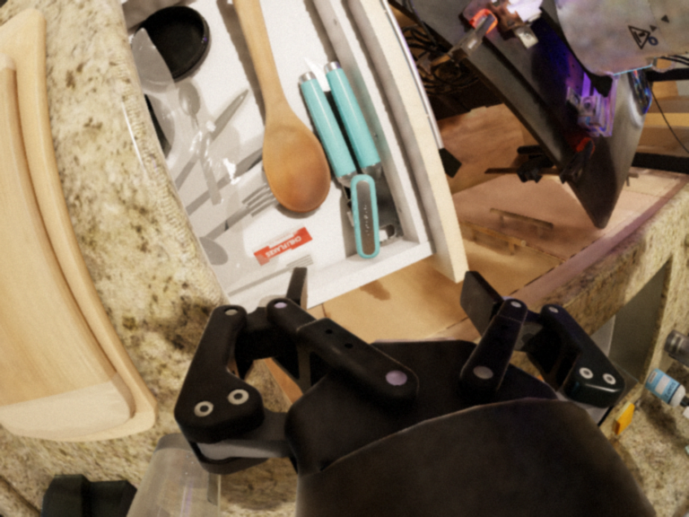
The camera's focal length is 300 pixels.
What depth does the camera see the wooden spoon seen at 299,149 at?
approx. 303 millimetres

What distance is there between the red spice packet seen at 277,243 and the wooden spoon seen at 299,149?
approx. 106 millimetres

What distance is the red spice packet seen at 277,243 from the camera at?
approx. 335 millimetres

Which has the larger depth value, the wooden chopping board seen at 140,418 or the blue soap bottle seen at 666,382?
the blue soap bottle

